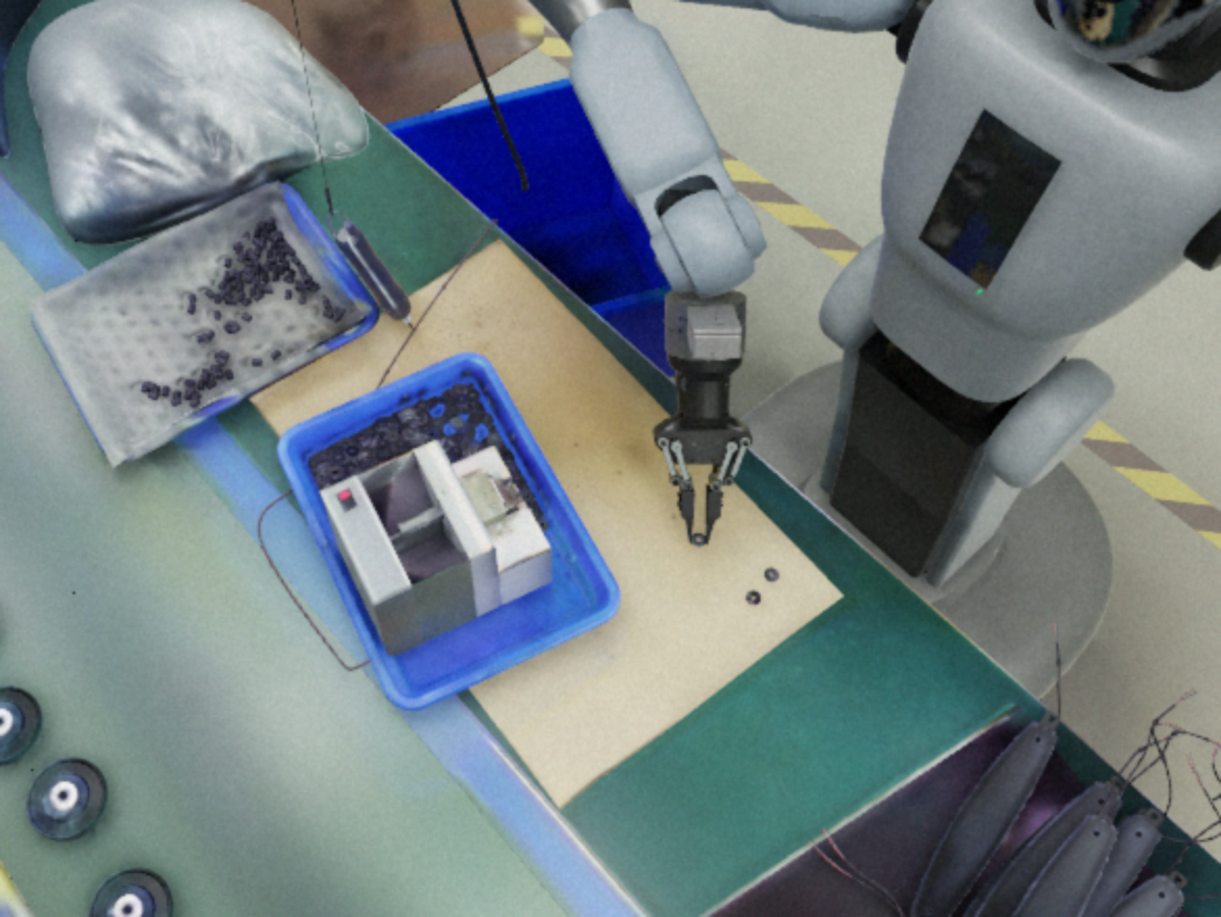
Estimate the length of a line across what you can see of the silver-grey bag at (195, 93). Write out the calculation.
True size ~ 34.6 cm
Edges: (44, 144), (310, 56)
Apparent size = sqrt((310 - 44)**2 + (144 - 56)**2) = 280 px
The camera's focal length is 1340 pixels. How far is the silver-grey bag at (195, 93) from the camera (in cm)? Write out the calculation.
Depth = focal length * true size / apparent size = 1340 * 34.6 / 280 = 165.6 cm
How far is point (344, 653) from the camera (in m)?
1.325
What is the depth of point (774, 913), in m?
1.178
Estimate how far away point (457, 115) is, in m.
2.241
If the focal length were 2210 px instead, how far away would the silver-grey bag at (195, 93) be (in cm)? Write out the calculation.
Depth = focal length * true size / apparent size = 2210 * 34.6 / 280 = 273.1 cm
